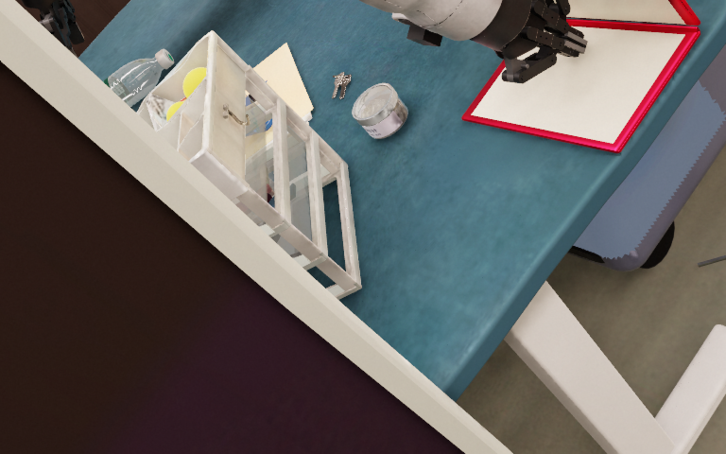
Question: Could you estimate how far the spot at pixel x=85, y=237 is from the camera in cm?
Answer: About 55.3 centimetres from the camera.

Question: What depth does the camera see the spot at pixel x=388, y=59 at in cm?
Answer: Close to 119.1 centimetres.

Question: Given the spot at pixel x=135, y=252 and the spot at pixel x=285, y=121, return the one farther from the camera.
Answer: The more distant is the spot at pixel x=285, y=121.

